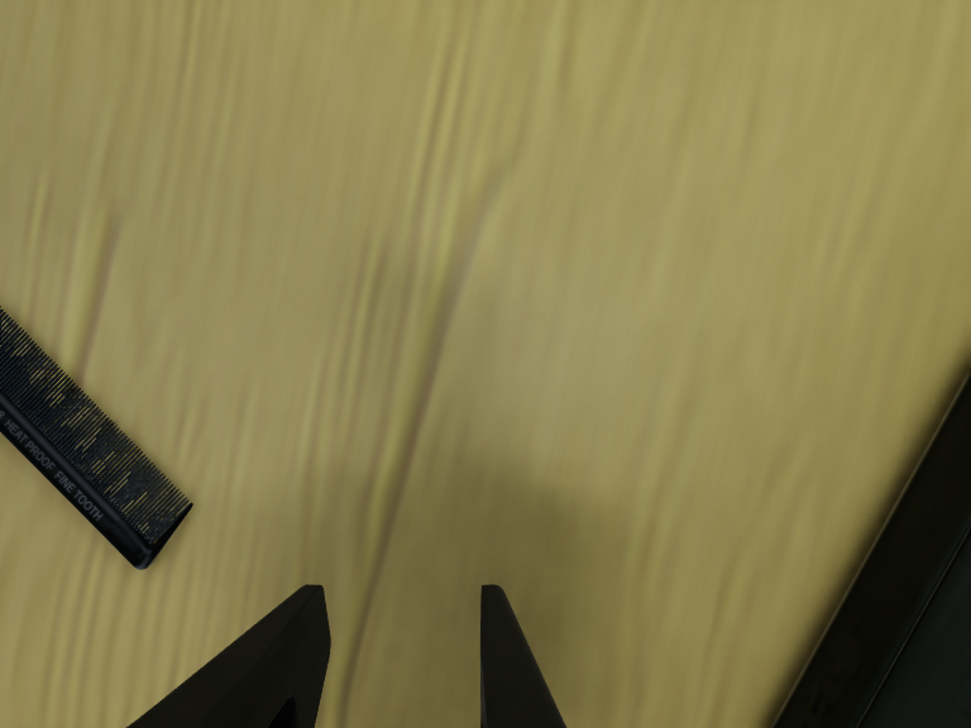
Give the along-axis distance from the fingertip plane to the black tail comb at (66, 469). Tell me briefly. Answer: Around 2.9 inches to go.
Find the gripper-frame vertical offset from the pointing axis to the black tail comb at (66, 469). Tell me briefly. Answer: It's 0.7 inches down in the gripper's frame.
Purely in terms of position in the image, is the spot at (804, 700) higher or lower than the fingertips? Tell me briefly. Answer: In the image, the spot at (804, 700) appears lower than the fingertips.
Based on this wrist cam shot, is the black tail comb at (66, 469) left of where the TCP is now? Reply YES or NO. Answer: YES
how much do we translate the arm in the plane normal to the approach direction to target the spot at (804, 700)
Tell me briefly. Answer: Move 4.1 inches right and 2.8 inches down.
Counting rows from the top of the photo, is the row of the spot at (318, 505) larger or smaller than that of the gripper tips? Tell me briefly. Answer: The row number is smaller for the spot at (318, 505).
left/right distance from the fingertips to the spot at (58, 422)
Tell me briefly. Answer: Just about 4.9 inches left.
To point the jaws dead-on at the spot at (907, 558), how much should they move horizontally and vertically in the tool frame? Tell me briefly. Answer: You'd move 4.9 inches right and 1.1 inches down.
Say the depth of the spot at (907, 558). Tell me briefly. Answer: Around 5.2 inches.
